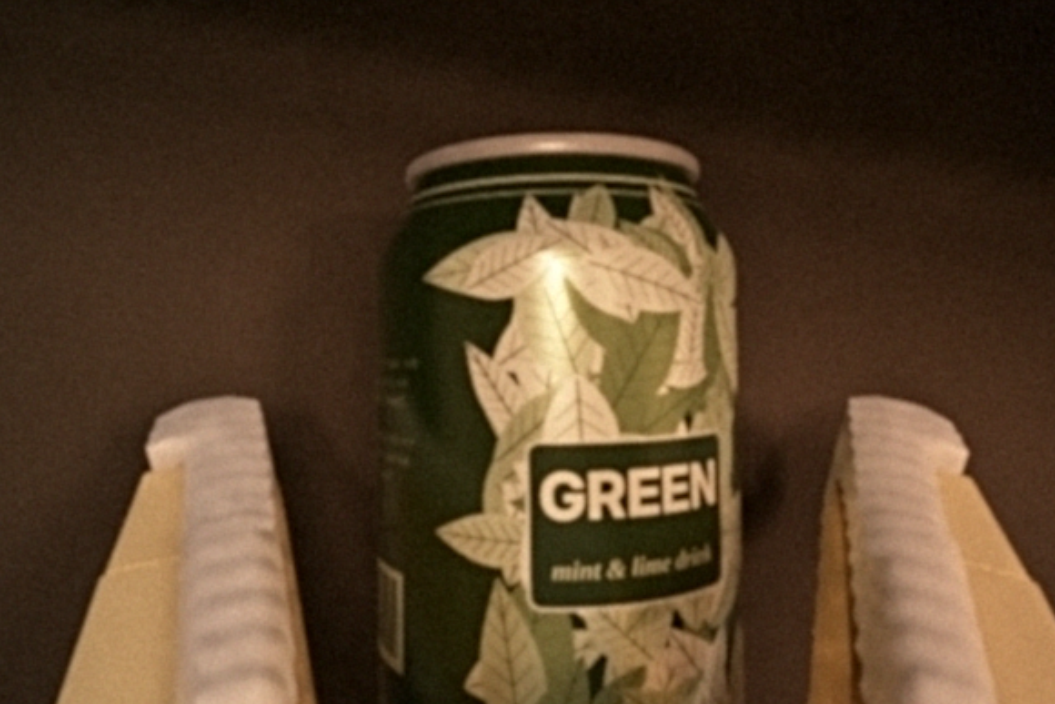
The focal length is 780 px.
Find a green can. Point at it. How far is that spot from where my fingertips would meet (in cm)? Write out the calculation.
Where the fingertips would meet: at (550, 407), depth ≈ 15.7 cm
Green can: at (544, 646), depth ≈ 11.2 cm
Forward = object depth - fingertip depth = 11.2 - 15.7 = -4.5 cm
Right of the fingertips ≈ -0.3 cm
Down from the fingertips ≈ 3.0 cm
Distance = √(forward² + right² + down²) = √((-4.5)² + (-0.3)² + 3.0²) = 5.4 cm
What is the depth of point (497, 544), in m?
0.114
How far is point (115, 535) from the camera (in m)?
0.178
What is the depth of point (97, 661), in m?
0.087
